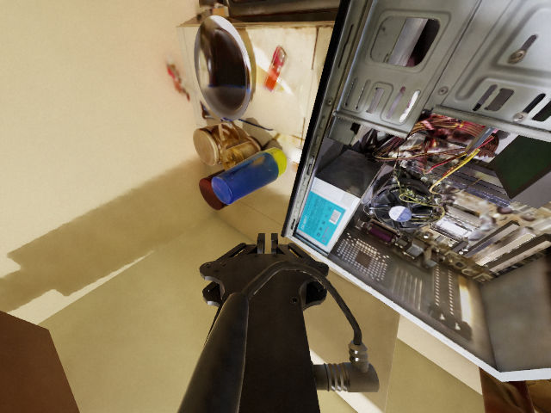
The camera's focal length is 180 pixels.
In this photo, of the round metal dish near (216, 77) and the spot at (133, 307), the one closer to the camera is the round metal dish near (216, 77).
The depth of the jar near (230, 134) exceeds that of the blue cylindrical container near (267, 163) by 10.2 cm.
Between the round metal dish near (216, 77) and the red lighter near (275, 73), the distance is 20.8 cm.
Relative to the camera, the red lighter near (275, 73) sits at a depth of 37.8 cm.
